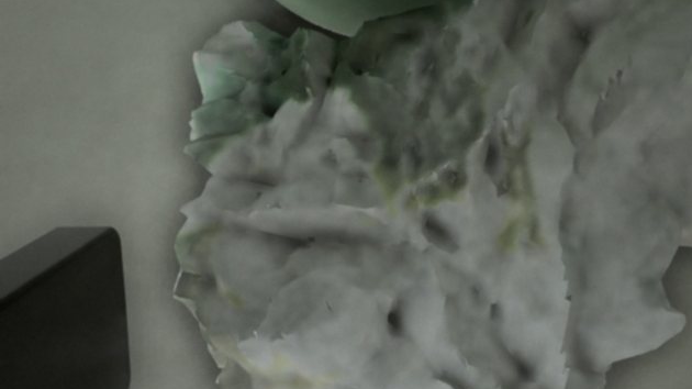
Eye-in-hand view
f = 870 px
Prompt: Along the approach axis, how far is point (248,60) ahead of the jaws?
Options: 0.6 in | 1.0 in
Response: 0.6 in

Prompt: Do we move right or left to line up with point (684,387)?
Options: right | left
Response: right

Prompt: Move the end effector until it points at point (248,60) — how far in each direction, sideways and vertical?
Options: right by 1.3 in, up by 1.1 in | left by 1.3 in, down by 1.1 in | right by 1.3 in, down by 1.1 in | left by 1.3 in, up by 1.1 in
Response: left by 1.3 in, up by 1.1 in

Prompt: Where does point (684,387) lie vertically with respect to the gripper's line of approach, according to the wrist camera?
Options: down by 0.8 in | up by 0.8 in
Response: down by 0.8 in

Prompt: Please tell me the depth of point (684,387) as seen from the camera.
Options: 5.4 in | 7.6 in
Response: 5.4 in

